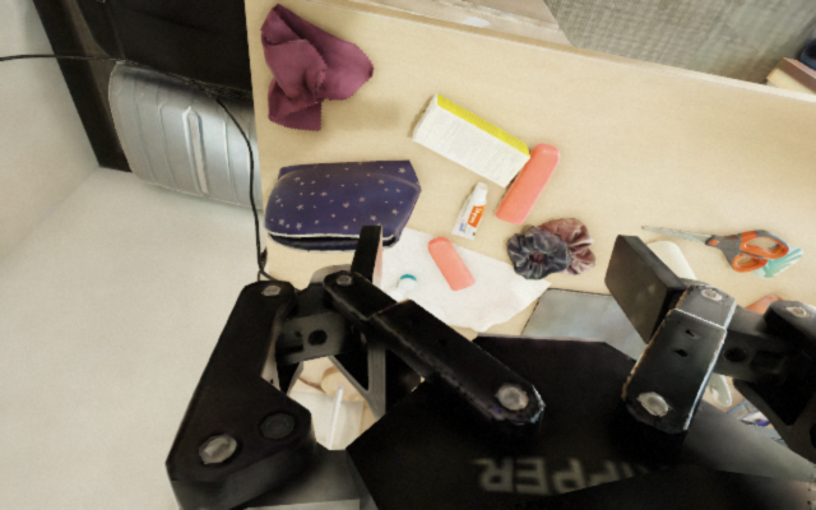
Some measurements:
> After going 0.15 meters forward, am I still short of the purple cloth near x=341, y=68?
Yes
> What's the camera's distance to the dark blue pouch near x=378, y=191? [meters]
It's about 0.504 meters away.
> how far sideways is the dark blue pouch from the tool tip
[meters]
Close to 0.077 meters left.
